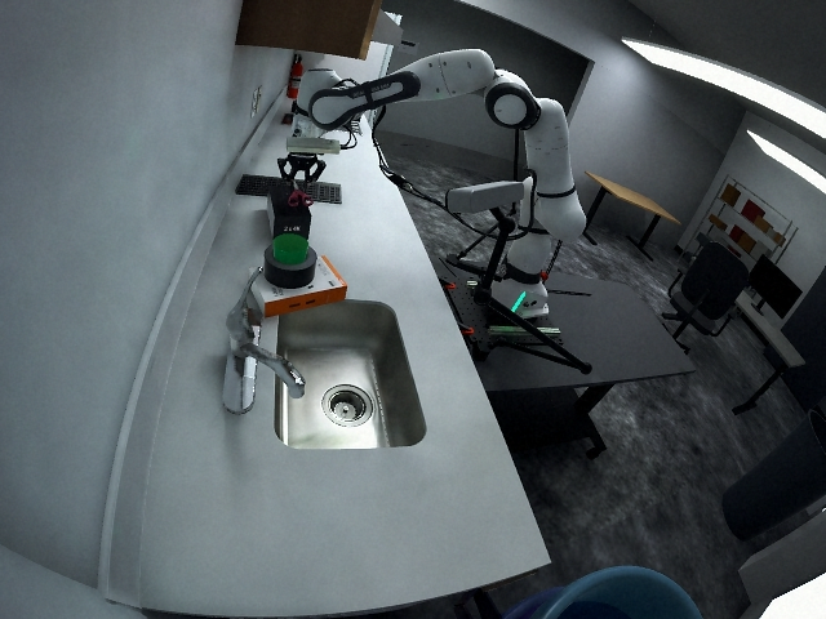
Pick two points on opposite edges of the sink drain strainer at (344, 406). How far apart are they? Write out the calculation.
True span ≈ 8.0 cm
Endpoints: (329, 406), (363, 406)
Span in the image = 363 - 329 = 34 px
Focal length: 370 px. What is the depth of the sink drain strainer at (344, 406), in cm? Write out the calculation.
Distance = focal length · true span / span in the image = 370 · 8.0 / 34 = 87.1 cm
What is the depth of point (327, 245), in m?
1.008
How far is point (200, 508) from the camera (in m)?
0.419
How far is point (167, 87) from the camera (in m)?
0.402
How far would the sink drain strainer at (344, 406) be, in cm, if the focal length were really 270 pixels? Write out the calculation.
Distance = focal length · true span / span in the image = 270 · 8.0 / 34 = 63.5 cm
